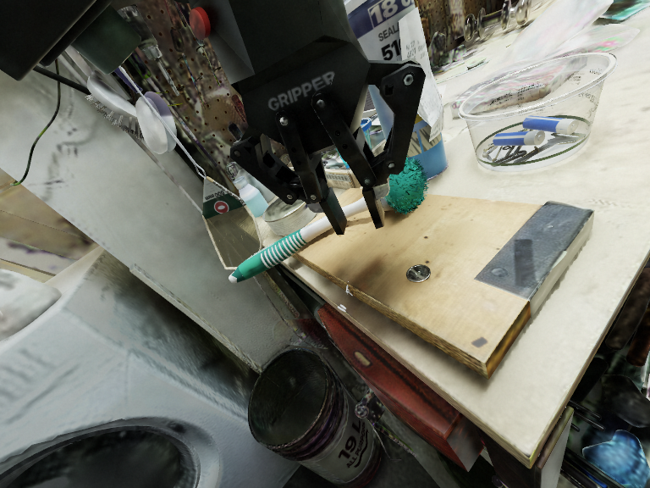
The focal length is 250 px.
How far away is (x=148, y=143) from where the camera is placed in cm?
34.5

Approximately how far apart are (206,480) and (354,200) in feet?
3.00

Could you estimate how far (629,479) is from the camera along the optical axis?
0.20 m

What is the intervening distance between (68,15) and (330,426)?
784 millimetres

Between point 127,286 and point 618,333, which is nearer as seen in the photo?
point 618,333

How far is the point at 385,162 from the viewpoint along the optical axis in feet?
0.52

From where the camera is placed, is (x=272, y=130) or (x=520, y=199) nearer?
(x=272, y=130)

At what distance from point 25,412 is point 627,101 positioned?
101.5 cm

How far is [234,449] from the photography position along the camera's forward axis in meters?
0.74

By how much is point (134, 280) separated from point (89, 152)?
0.48 meters

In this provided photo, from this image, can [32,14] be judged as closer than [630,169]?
Yes

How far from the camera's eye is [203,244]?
2.042 ft

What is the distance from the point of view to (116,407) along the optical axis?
53.9 centimetres

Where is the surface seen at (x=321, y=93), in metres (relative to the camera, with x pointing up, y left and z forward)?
(0.082, 0.002, 0.136)

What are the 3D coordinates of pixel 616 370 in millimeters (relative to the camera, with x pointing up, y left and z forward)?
(-134, -308, 264)

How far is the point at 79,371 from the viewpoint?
0.50 metres

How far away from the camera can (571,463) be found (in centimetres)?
21.6
